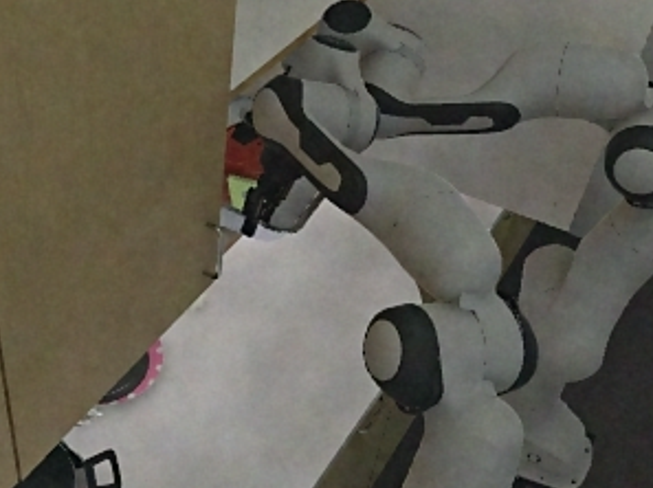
> Which is closest to the camera between the spot at pixel (577, 29) and the spot at pixel (476, 484)? Answer in JSON.
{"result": "spot at pixel (476, 484)"}
> Which is closest to the camera between the spot at pixel (612, 355) and the spot at pixel (438, 236)? Answer in JSON.
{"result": "spot at pixel (438, 236)"}
> Which is closest to the camera between the spot at pixel (592, 383) and the spot at pixel (651, 214)? Answer in JSON.
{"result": "spot at pixel (651, 214)"}
> What distance is the spot at pixel (443, 91) from the camera at in m? Answer in JSON.
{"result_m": 1.64}
> how far is the spot at pixel (592, 383) from the spot at pixel (577, 29) in real life
Use m. Answer in JSON.
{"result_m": 1.81}
